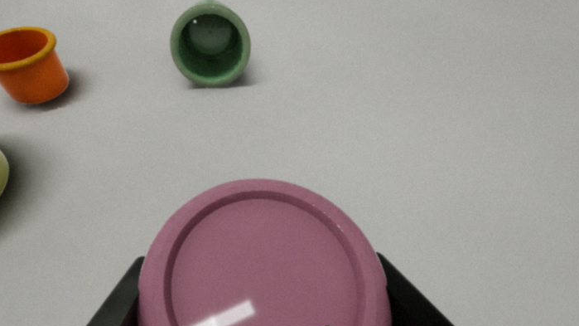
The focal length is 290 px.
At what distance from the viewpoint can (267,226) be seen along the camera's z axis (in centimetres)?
6.1

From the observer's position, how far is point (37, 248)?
0.390 feet

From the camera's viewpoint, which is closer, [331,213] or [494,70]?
[331,213]

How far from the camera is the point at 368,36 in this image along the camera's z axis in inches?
11.44

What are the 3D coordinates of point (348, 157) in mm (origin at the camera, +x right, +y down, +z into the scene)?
(33, -2, 190)

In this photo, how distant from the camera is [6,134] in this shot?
158 mm

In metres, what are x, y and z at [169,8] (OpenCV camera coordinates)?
(-0.125, -0.155, 0.286)

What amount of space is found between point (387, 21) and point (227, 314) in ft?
1.064

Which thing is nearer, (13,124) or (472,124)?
(13,124)

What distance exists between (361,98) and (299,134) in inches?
2.48

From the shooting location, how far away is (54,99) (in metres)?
0.184

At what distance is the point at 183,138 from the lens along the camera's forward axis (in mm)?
179

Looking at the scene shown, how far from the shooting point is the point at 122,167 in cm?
15.7

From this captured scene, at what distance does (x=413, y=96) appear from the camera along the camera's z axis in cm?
23.9

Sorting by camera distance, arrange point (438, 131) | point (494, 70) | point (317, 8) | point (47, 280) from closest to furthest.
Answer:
point (47, 280), point (438, 131), point (494, 70), point (317, 8)

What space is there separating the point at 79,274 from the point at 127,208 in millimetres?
39

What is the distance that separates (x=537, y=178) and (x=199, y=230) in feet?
0.706
